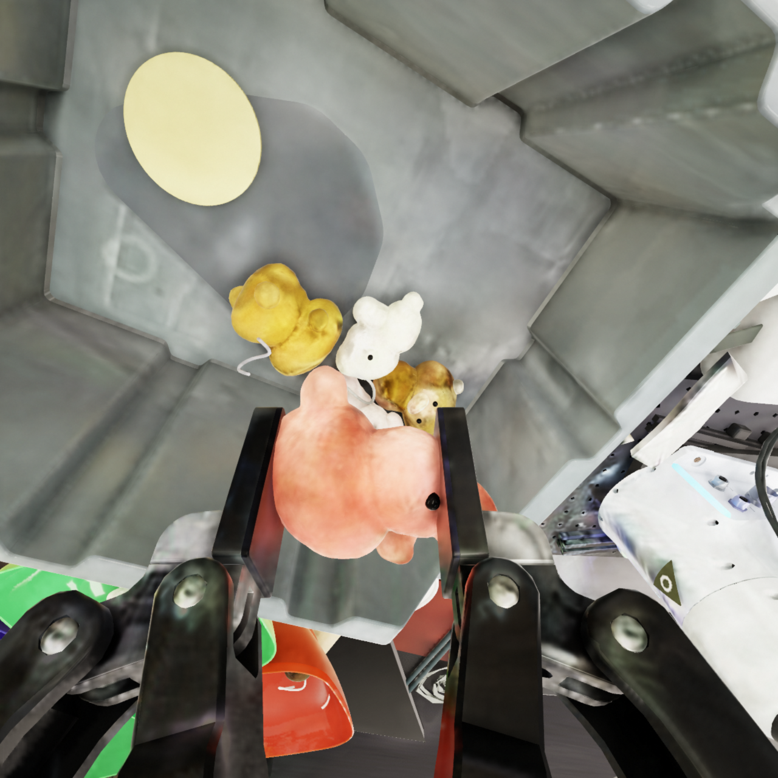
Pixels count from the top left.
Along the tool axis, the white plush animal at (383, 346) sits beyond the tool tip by 13.4 cm.
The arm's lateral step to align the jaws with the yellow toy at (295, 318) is 5.1 cm left.
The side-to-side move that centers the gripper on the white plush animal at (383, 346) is 0.3 cm right.
